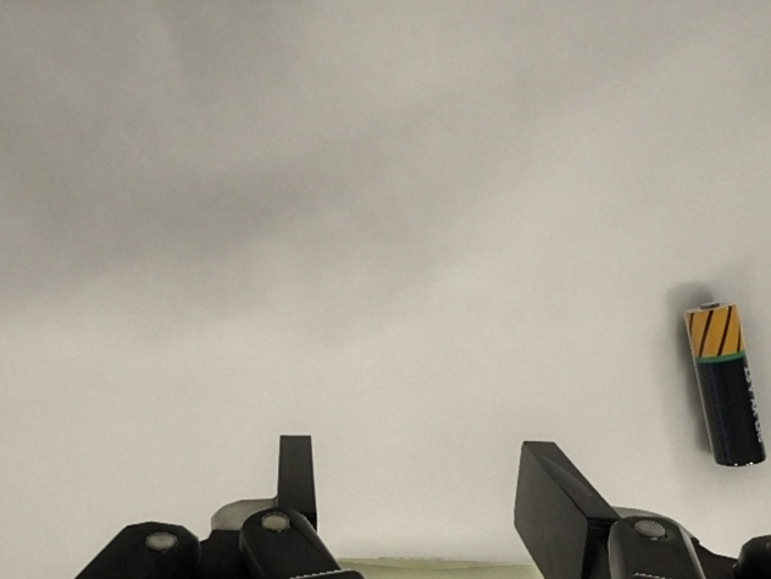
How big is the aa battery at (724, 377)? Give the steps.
Real span ~ 5.1 cm
Edges: (709, 303), (742, 466)
Apparent span = sqrt((742 - 709)**2 + (466 - 303)**2) = 166 px
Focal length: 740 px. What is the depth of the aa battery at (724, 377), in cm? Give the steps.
Distance from the camera = focal length * real span / apparent span = 740 * 5.1 / 166 = 22.7 cm
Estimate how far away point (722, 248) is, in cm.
23.6
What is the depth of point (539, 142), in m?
0.235
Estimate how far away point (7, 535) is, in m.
0.247
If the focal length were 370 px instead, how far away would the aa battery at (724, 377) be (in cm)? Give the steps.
Distance from the camera = focal length * real span / apparent span = 370 * 5.1 / 166 = 11.4 cm
